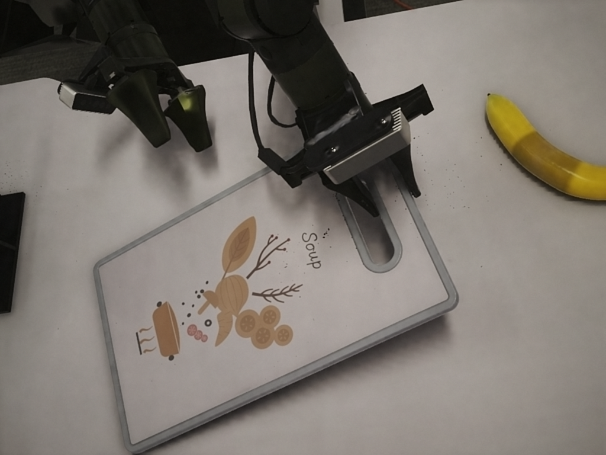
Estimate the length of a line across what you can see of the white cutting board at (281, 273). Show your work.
Real span ≈ 36.4 cm
Opposite edges: (107, 353), (419, 211)
Span in the image = sqrt((419 - 107)^2 + (353 - 211)^2) = 343 px
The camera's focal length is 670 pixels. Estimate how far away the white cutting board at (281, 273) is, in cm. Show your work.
Distance = focal length * real span / span in the image = 670 * 36.4 / 343 = 71.1 cm
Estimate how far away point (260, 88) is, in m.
0.847
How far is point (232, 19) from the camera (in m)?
0.520
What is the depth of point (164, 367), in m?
0.687
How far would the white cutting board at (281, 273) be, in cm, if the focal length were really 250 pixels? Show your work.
Distance = focal length * real span / span in the image = 250 * 36.4 / 343 = 26.5 cm
